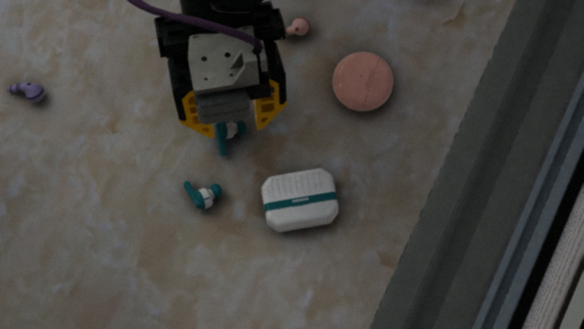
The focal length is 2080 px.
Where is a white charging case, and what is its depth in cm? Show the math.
Location: (298, 191)
Opposite edges: (263, 206), (336, 193)
Apparent size = √((336 - 263)² + (206 - 193)²) = 74 px
Actual size ≈ 6.1 cm
Distance from the camera = focal length × actual size / apparent size = 2080 × 6.1 / 74 = 171.5 cm
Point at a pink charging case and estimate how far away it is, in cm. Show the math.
Location: (360, 72)
Opposite edges: (332, 81), (393, 81)
Apparent size = 393 - 332 = 61 px
Actual size ≈ 5.1 cm
Distance from the camera = focal length × actual size / apparent size = 2080 × 5.1 / 61 = 173.9 cm
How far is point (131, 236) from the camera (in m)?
1.733
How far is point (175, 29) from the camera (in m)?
1.673
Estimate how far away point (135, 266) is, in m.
1.724
